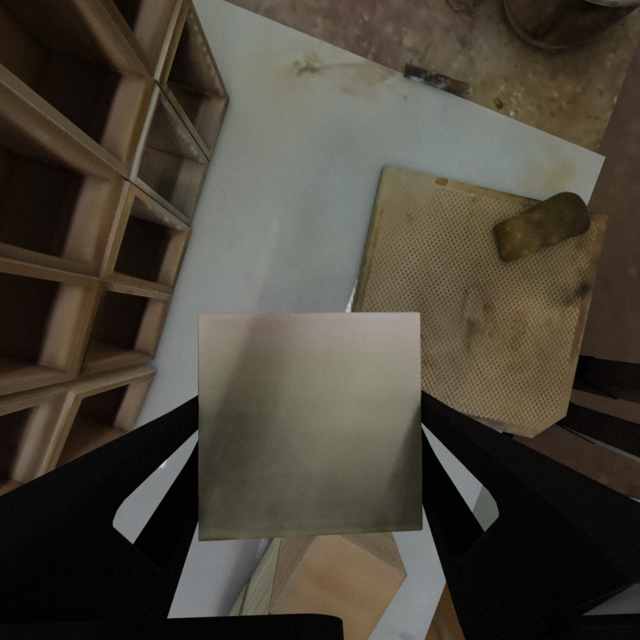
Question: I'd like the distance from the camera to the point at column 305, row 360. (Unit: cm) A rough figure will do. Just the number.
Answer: 8

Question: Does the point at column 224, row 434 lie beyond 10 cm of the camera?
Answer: no

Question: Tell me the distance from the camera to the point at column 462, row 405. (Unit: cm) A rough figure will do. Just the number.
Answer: 25

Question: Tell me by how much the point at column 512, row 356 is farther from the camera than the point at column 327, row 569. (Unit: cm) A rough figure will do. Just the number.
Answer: 8

